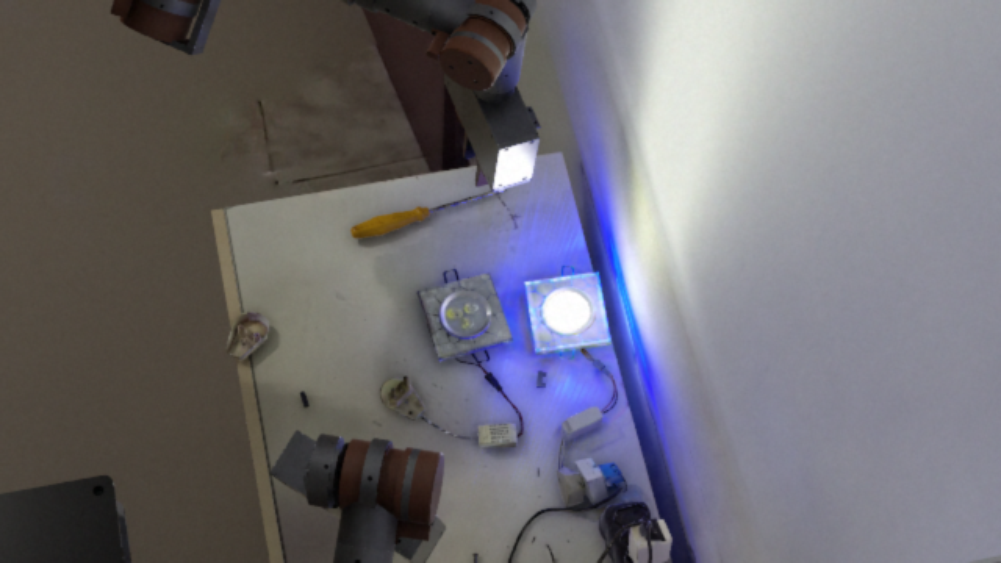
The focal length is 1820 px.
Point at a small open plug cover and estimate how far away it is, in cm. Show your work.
Location: (252, 329)
Edges: (227, 353), (264, 316)
Apparent size = sqrt((264 - 227)**2 + (353 - 316)**2) = 52 px
Physical size ~ 5.5 cm
Depth = focal length * physical size / apparent size = 1820 * 5.5 / 52 = 192.5 cm
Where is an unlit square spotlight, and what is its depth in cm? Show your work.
Location: (455, 327)
Edges: (428, 328), (500, 305)
Apparent size = sqrt((500 - 428)**2 + (328 - 305)**2) = 76 px
Physical size ~ 8.1 cm
Depth = focal length * physical size / apparent size = 1820 * 8.1 / 76 = 194.0 cm
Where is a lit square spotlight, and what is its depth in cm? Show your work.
Location: (552, 305)
Edges: (530, 319), (605, 305)
Apparent size = sqrt((605 - 530)**2 + (319 - 305)**2) = 76 px
Physical size ~ 8.1 cm
Depth = focal length * physical size / apparent size = 1820 * 8.1 / 76 = 194.0 cm
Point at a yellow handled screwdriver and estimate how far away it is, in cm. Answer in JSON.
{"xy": [374, 229], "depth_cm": 197.3}
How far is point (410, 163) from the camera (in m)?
2.893
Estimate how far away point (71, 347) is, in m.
2.721
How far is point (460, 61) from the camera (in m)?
1.650
